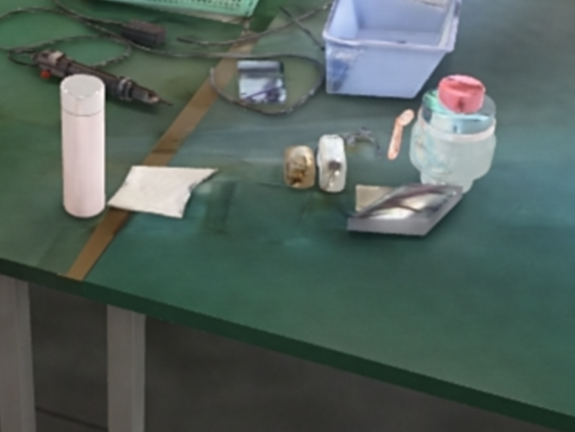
Find how much deeper the blue plastic basket @ <407, 31> is than the white square sheet @ <146, 181> in this image. Reply in plain English.
It's 0.48 m farther away.
Range to the dark electric screwdriver @ <53, 66>? Reply in plain English.
The depth is 2.25 m.
is the big water bottle @ <454, 145> further away than 1.3 m from cam
yes
So is the point at <530, 131> further from the camera than 1.3 m, would you say?
yes
Tell me if the point at <177, 383> is beyond 7 m from the camera.
no
What's the spatial distance between the point at <62, 372> and the blue plastic basket @ <407, 31>? Reply in plain English.
The distance is about 1.03 m.
